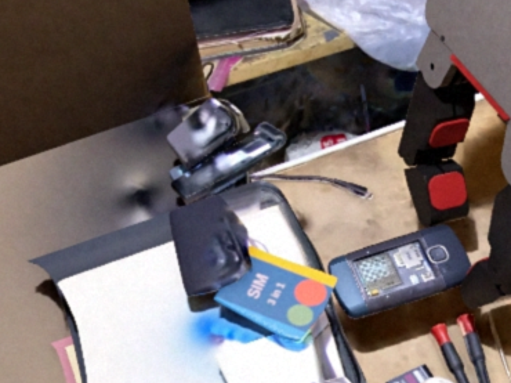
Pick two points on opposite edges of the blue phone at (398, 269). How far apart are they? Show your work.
True size: about 5.9 cm
Edges: (389, 239), (409, 302)
Apparent size = sqrt((409 - 389)^2 + (302 - 239)^2) = 66 px
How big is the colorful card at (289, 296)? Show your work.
True size: about 6.0 cm
Edges: (246, 273), (320, 313)
Apparent size = sqrt((320 - 246)^2 + (313 - 273)^2) = 84 px
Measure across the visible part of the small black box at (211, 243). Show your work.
True size: about 5.4 cm
Edges: (175, 252), (248, 235)
Apparent size = sqrt((248 - 175)^2 + (252 - 235)^2) = 75 px
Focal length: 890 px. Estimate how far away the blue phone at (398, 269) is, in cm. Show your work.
Distance from the camera = focal length * true size / apparent size = 890 * 5.9 / 66 = 79.6 cm
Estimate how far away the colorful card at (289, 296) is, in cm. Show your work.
Distance from the camera = focal length * true size / apparent size = 890 * 6.0 / 84 = 63.6 cm
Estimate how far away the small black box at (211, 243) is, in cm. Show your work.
Distance from the camera = focal length * true size / apparent size = 890 * 5.4 / 75 = 64.1 cm
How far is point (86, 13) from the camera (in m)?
0.721
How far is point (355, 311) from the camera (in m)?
0.734
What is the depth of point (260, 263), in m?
0.624
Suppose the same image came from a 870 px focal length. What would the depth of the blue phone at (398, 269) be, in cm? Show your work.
Distance from the camera = focal length * true size / apparent size = 870 * 5.9 / 66 = 77.8 cm
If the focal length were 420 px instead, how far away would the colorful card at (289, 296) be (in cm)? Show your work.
Distance from the camera = focal length * true size / apparent size = 420 * 6.0 / 84 = 30.0 cm
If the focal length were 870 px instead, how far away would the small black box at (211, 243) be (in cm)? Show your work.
Distance from the camera = focal length * true size / apparent size = 870 * 5.4 / 75 = 62.6 cm
